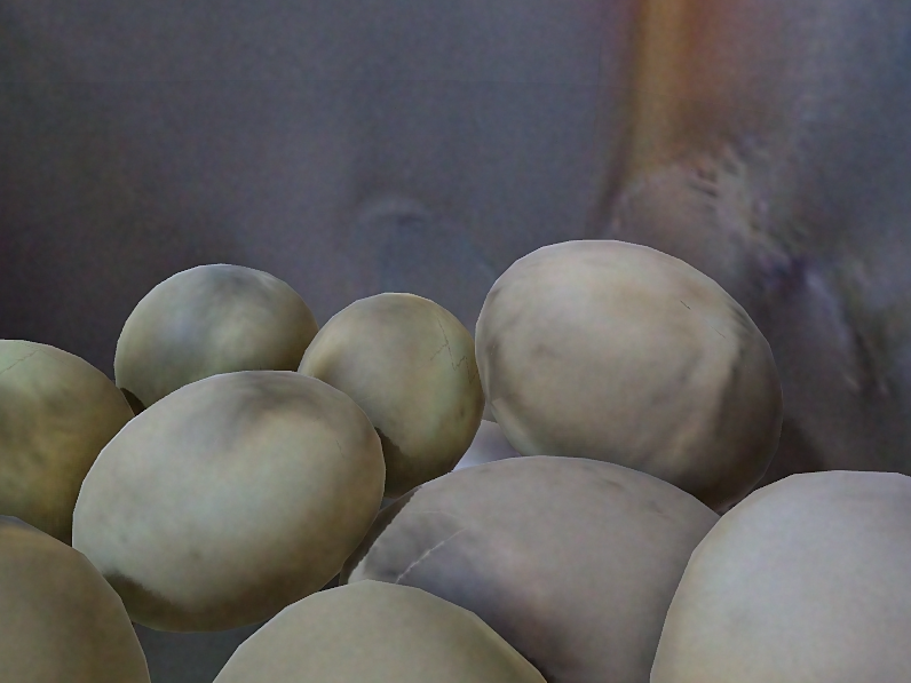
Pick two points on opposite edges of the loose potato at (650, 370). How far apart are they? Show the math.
Real size ≈ 4.2 cm
Edges: (478, 320), (783, 409)
Apparent size = √((783 − 478)² + (409 − 320)²) = 318 px
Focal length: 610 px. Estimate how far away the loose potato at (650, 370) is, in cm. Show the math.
Distance = focal length × real size ÷ apparent size = 610 × 4.2 ÷ 318 = 8.1 cm
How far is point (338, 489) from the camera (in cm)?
6.7
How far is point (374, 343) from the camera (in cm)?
8.8
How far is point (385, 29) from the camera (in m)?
0.136
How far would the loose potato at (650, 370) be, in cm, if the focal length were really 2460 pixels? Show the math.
Distance = focal length × real size ÷ apparent size = 2460 × 4.2 ÷ 318 = 32.5 cm
